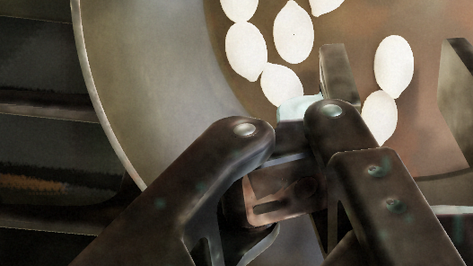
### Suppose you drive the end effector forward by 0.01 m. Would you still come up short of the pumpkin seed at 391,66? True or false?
True

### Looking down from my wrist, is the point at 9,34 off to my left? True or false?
True

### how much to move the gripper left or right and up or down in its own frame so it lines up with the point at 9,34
Left by 0.144 m, down by 0.021 m

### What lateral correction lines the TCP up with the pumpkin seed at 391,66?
Right by 0.006 m

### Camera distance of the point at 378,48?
0.193 m

